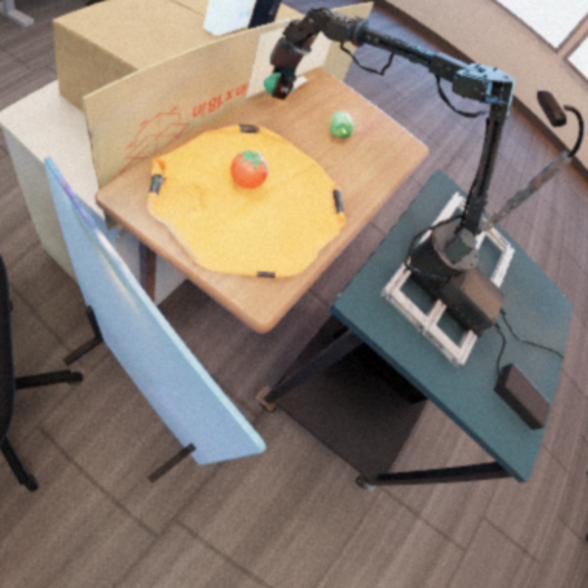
The width across the red tomato located at (255, 168) works out to 6.0 centimetres.
The camera sees the orange cloth located at (219, 229) at a depth of 57.3 centimetres.
The red tomato located at (255, 168) has a depth from the camera of 57.5 centimetres.
